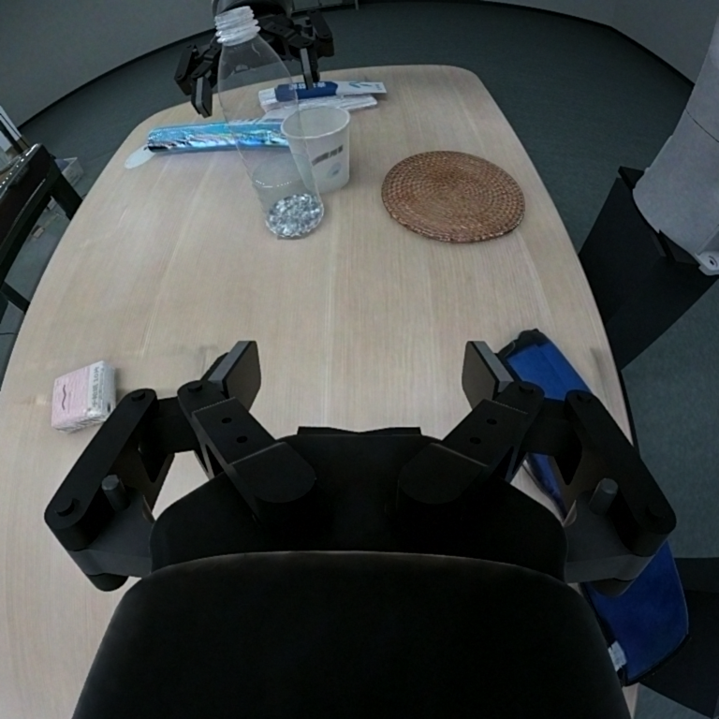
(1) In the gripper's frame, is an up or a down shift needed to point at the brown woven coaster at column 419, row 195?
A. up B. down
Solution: A
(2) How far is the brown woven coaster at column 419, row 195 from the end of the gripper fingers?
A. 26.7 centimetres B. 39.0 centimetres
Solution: A
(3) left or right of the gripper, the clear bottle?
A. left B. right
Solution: A
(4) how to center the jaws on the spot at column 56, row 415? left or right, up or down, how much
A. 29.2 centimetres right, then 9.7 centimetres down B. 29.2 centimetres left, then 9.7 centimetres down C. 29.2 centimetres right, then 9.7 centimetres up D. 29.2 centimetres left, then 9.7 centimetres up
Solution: B
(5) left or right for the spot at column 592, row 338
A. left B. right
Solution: B
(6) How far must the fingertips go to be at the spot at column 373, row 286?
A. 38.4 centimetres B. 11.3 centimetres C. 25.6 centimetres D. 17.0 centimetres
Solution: D
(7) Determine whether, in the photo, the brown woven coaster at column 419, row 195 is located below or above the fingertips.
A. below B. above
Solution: B
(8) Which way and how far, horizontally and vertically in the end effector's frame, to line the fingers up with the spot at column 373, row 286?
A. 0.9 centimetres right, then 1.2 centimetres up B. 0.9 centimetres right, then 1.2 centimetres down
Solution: B
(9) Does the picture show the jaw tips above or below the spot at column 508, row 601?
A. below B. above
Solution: B
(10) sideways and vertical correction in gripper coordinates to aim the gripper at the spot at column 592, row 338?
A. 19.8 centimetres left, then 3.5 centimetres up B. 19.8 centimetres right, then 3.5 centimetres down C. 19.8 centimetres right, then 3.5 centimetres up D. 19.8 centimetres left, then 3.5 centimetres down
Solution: B
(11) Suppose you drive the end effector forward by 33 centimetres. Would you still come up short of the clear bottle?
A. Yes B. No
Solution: B
